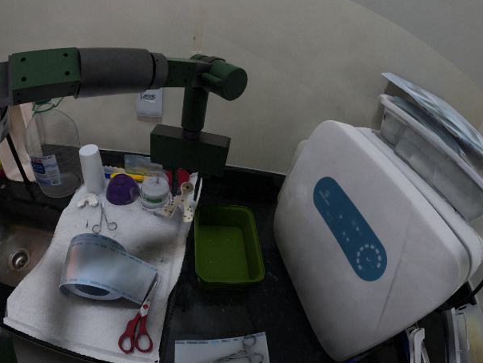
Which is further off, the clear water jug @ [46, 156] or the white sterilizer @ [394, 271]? the clear water jug
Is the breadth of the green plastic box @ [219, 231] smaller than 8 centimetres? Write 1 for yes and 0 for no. 0
